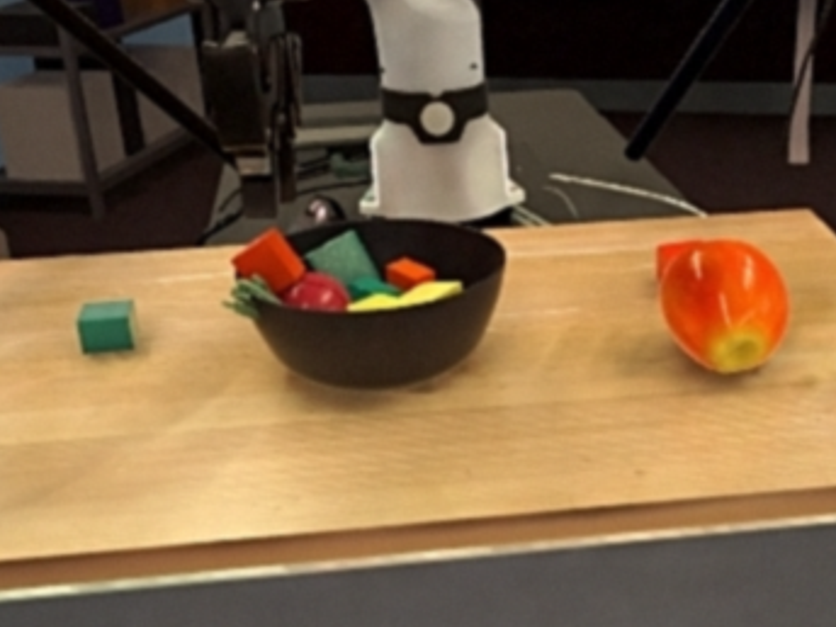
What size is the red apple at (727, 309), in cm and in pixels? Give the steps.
Real size ≈ 8.4 cm
Edge pixels: (695, 244), (755, 365)
Apparent size = √((755 - 695)² + (365 - 244)²) = 135 px
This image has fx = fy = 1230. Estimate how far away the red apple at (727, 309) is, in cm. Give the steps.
Depth = focal length · real size / apparent size = 1230 · 8.4 / 135 = 76.5 cm
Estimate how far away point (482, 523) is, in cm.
62.8
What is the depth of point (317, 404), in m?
0.746
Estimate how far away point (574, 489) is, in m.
0.649
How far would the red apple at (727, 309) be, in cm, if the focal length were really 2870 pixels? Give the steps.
Depth = focal length · real size / apparent size = 2870 · 8.4 / 135 = 178.6 cm
